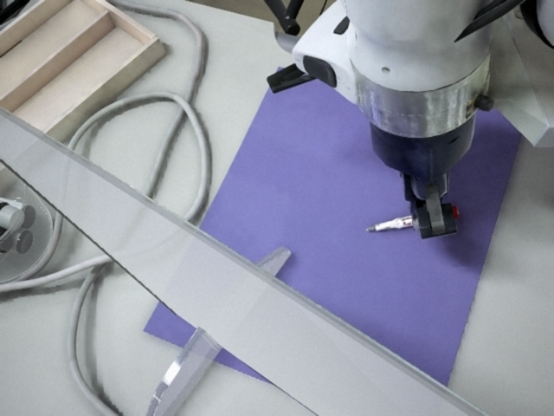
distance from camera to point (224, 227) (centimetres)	68.0
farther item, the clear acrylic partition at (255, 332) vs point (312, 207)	point (312, 207)
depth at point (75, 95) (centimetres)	80.9
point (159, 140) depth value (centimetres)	75.4
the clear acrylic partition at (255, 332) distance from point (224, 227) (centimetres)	34.4
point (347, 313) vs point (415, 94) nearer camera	point (415, 94)
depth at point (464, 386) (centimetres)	56.4
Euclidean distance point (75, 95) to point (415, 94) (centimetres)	49.2
